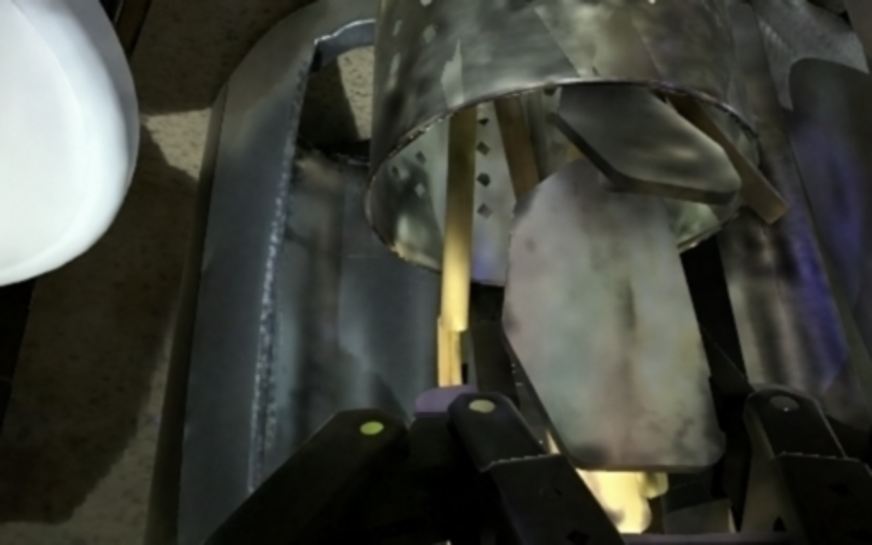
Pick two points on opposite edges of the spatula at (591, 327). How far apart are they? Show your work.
Real size ≈ 3.9 cm
Endpoints: (506, 350), (691, 301)
Apparent size = sqrt((691 - 506)^2 + (350 - 301)^2) = 191 px
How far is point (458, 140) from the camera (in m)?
0.261
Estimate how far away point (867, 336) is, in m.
0.274
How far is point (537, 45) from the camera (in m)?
0.183
